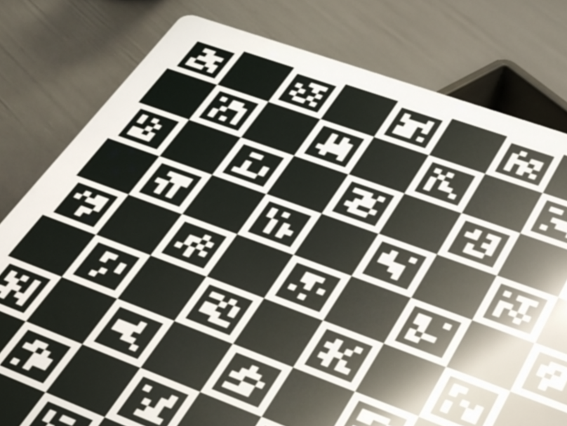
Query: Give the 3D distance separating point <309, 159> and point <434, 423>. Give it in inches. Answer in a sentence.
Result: Point <434, 423> lies at a distance from point <309, 159> of about 4.5 inches.
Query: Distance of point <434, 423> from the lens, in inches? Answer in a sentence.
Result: The distance from the camera to point <434, 423> is 17.6 inches.
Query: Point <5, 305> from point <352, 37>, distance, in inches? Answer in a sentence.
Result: The straight-line distance between point <5, 305> and point <352, 37> is 11.9 inches.
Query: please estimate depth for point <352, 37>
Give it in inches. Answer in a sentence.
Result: The estimated depth of point <352, 37> from the camera is 29.0 inches.
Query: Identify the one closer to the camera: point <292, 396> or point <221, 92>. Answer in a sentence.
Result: The nearer to the camera, of point <292, 396> and point <221, 92>, is point <292, 396>.
